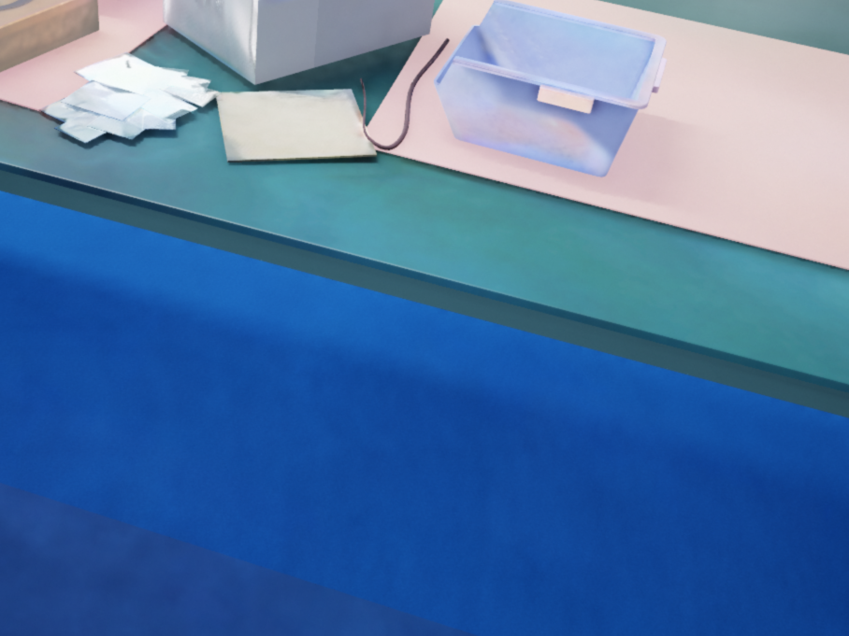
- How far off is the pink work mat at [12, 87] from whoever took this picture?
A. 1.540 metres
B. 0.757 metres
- B
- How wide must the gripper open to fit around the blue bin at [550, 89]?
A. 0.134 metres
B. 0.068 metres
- A
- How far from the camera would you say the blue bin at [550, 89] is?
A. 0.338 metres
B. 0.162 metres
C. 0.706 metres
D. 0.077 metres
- C
